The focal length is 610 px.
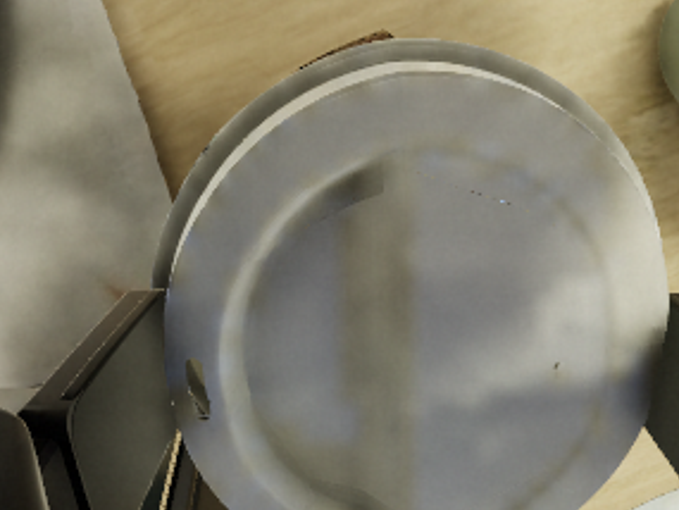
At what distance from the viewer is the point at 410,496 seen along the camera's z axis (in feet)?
0.301

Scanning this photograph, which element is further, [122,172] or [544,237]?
[122,172]

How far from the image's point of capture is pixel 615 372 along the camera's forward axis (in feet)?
0.274

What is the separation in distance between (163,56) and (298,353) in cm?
14.2

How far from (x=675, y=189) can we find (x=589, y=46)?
66mm

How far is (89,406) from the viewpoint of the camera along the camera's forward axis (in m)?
0.059

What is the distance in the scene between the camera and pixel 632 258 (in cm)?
7.8

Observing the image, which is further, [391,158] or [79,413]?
[391,158]

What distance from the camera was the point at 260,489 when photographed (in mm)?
91

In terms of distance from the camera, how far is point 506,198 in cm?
7.7

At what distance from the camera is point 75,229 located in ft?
0.699

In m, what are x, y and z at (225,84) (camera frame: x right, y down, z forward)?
(-0.039, -0.057, 0.196)

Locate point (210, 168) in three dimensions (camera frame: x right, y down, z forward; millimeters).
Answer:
(-19, -13, 86)

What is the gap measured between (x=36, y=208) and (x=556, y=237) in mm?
195

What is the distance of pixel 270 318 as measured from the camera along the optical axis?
0.289 ft

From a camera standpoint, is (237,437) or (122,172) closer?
(237,437)

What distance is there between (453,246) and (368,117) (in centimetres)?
2.0
